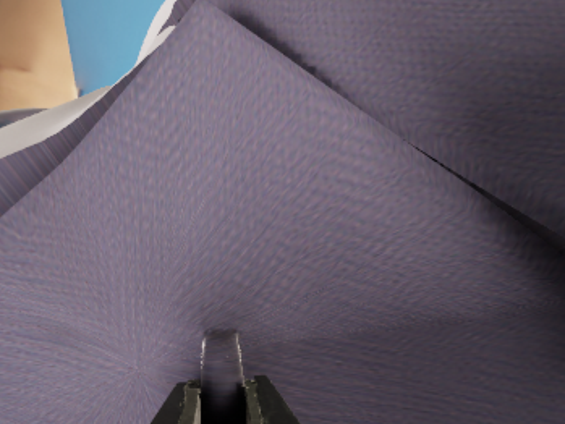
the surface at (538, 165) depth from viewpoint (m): 0.12
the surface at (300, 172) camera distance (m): 0.12
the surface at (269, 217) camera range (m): 0.12
